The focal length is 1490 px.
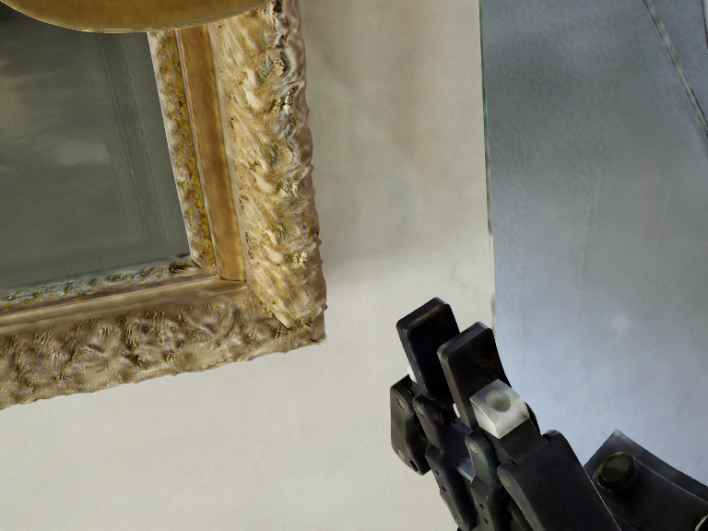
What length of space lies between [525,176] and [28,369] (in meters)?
1.568

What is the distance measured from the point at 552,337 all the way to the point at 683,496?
1.425m

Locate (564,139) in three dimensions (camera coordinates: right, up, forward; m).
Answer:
(0.328, 0.196, 2.321)

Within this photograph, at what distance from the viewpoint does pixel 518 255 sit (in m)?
2.193

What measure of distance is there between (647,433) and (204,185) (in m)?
1.380

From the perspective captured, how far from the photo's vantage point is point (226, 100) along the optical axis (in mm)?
671

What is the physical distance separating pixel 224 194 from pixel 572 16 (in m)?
1.841

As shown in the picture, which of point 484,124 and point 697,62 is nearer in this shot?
point 484,124

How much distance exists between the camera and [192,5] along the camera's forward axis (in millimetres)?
551

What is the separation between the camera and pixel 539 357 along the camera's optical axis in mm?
2083

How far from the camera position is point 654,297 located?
2125mm

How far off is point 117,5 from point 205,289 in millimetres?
289

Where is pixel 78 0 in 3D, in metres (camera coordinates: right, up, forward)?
(-0.095, 0.091, 0.513)

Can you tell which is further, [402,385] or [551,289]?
[551,289]

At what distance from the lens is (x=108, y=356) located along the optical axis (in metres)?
0.791

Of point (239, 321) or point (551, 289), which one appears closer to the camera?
point (239, 321)

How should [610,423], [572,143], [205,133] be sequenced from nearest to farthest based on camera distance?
[205,133]
[610,423]
[572,143]

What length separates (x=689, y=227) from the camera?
2.195 m

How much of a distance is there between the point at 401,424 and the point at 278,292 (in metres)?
0.159

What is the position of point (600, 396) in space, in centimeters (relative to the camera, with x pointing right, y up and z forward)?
(33.7, -17.9, 203.4)

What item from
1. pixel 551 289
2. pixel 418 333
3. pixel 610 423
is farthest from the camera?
pixel 551 289

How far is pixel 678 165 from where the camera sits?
2267mm

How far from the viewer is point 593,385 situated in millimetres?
2046
